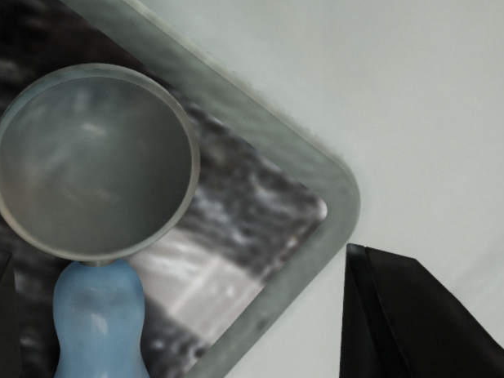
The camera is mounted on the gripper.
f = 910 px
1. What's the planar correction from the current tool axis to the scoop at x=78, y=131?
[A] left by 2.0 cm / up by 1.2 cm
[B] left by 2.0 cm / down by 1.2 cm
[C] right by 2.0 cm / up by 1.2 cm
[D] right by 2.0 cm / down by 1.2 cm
A
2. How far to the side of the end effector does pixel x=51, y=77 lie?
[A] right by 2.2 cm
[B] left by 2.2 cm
B
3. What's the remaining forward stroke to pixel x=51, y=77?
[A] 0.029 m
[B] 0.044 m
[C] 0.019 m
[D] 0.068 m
A
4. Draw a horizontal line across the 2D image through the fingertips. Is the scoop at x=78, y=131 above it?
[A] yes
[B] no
A
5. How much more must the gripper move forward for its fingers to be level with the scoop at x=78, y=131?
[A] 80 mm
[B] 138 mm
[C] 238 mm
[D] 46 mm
D
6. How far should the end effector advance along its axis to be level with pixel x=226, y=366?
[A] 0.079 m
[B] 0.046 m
B
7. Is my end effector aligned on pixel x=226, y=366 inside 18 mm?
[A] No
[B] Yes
A
